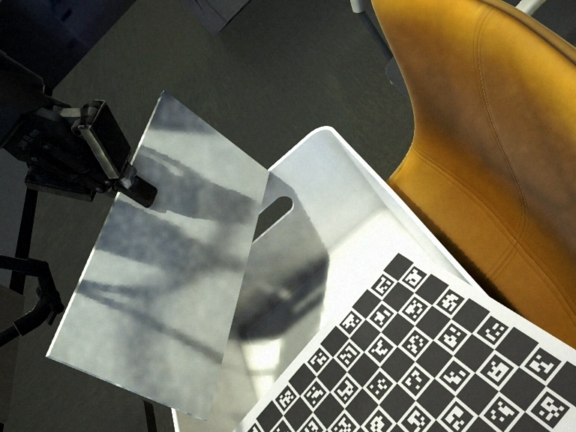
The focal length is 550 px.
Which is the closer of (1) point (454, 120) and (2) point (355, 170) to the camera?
(1) point (454, 120)

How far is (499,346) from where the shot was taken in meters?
0.364

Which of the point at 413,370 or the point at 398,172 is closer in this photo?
the point at 413,370

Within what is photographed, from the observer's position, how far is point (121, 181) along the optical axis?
475mm

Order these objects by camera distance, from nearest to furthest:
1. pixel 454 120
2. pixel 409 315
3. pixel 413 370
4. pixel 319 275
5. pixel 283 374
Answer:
pixel 413 370, pixel 409 315, pixel 283 374, pixel 454 120, pixel 319 275

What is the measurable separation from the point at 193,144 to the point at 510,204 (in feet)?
1.095

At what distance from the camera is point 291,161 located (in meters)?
0.660

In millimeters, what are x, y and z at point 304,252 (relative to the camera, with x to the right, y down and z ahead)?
(22, 48, 733)

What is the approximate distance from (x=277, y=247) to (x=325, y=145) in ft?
0.487

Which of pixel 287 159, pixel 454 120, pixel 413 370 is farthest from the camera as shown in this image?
pixel 287 159

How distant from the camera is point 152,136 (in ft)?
1.728

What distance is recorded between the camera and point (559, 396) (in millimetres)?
325

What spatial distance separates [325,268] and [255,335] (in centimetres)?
13.1

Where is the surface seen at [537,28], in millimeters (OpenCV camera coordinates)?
(163, -123, 361)

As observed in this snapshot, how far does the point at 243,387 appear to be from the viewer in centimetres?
66.2

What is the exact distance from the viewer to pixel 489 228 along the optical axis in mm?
615

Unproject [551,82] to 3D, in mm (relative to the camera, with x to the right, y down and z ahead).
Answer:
(163, -83, 341)

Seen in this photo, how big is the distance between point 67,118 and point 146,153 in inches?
3.92

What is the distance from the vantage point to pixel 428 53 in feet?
1.657

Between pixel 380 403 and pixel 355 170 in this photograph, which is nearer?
pixel 380 403

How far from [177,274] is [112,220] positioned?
7.6 centimetres

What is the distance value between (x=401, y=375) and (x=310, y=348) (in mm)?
90

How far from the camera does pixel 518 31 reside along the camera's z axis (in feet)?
1.228
